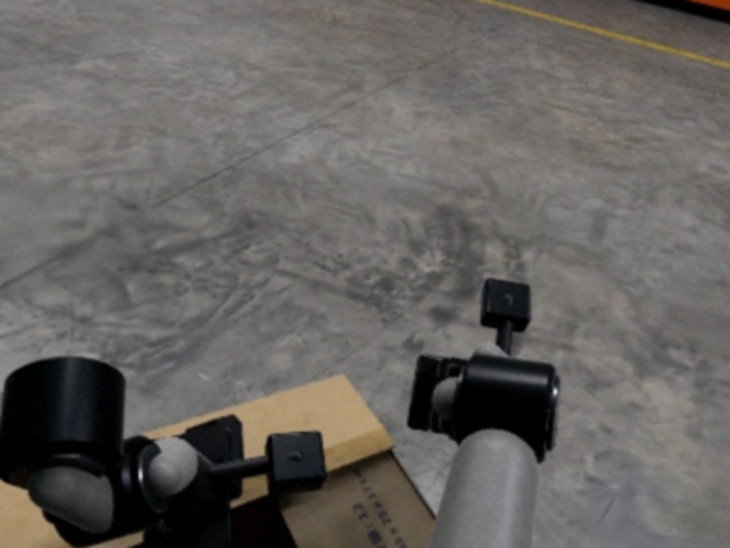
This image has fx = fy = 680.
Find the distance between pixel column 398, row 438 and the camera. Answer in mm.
1068

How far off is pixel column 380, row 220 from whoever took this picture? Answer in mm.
1603

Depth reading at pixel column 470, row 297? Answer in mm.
1384

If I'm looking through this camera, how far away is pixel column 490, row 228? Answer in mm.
1623

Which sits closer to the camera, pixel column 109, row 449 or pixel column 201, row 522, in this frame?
pixel column 109, row 449

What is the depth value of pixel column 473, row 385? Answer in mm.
418

